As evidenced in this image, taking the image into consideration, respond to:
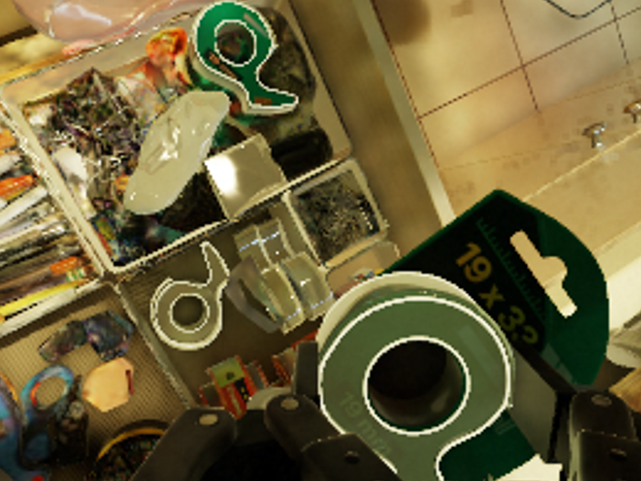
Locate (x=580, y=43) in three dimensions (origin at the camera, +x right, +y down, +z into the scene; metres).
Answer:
(0.742, -0.543, 1.500)

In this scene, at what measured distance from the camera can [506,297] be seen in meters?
0.167

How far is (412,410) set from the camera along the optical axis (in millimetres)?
163

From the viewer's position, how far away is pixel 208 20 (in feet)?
1.234

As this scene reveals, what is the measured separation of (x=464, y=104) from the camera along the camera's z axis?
137.7cm

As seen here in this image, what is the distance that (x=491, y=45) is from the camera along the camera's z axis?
1402 mm

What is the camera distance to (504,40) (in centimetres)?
141.5

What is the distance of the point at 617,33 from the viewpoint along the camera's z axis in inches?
60.76

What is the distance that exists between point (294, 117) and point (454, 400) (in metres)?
0.313

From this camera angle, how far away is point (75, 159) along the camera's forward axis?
15.19 inches

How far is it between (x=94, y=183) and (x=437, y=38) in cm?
117.5

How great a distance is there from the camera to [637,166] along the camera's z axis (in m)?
0.536

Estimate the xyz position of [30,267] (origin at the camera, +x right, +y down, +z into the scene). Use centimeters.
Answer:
(-22.0, 2.5, 37.0)

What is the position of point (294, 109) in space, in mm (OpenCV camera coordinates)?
(-22, -102, 421)
